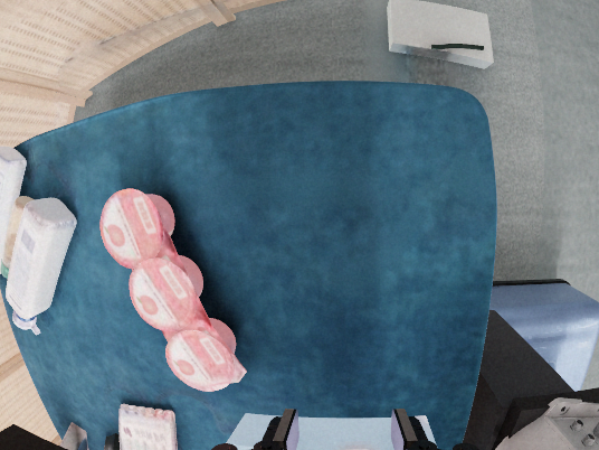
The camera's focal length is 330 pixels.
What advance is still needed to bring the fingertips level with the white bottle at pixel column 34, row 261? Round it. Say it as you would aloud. Eight centimetres
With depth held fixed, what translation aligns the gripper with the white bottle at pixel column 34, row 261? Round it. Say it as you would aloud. Thirty-four centimetres to the left, nine centimetres up
